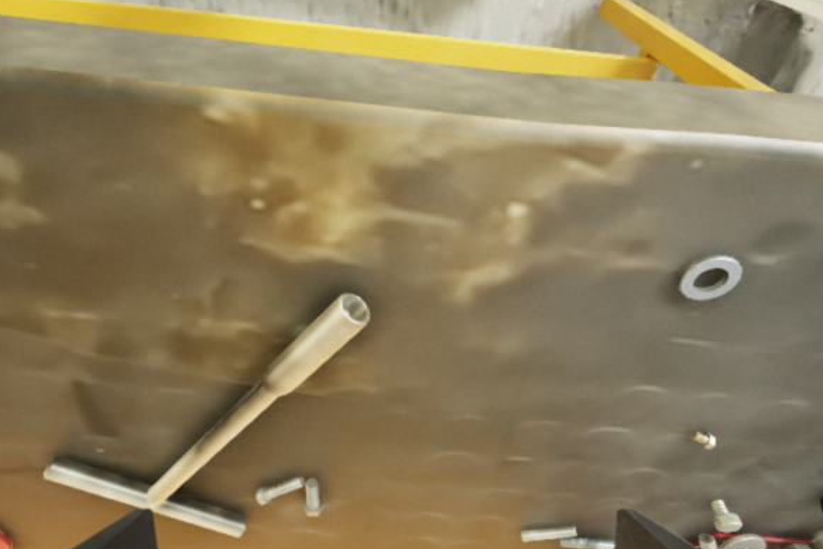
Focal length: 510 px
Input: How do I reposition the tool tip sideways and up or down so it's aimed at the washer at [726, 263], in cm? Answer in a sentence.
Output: Slide 10.3 cm right and 3.2 cm up.
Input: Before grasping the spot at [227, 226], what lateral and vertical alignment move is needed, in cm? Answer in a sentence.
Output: Slide 4.6 cm left and 4.4 cm up.
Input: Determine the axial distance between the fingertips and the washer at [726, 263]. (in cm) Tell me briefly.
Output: Roughly 7.1 cm ahead of the tips.
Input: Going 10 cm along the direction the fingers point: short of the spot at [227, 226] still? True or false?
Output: False
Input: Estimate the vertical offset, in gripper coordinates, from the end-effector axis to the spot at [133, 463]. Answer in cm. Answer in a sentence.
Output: Move the gripper 8.3 cm down.
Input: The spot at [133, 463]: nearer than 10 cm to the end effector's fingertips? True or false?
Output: False
